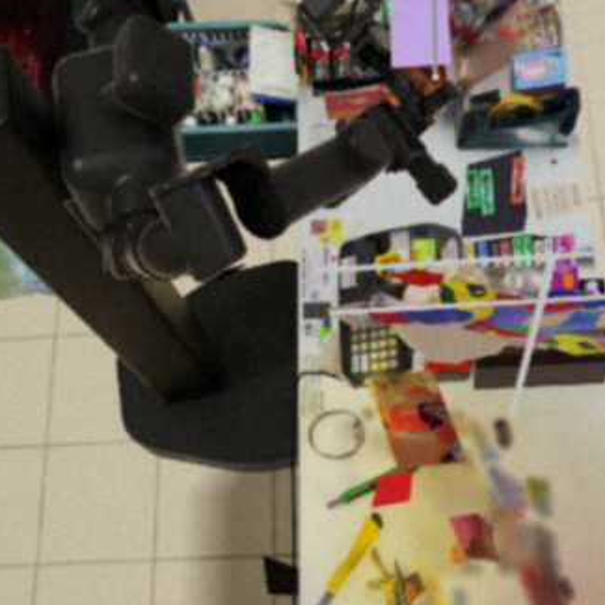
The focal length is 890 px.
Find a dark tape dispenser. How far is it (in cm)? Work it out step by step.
Location: (499, 120)
Edge pixels: (454, 121), (578, 116)
Apparent size = √((578 − 454)² + (121 − 116)²) = 124 px
True size ≈ 22.6 cm
Depth = focal length × true size ÷ apparent size = 890 × 22.6 ÷ 124 = 162.2 cm
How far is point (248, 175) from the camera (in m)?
1.07
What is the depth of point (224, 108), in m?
1.84
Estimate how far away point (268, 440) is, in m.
2.38
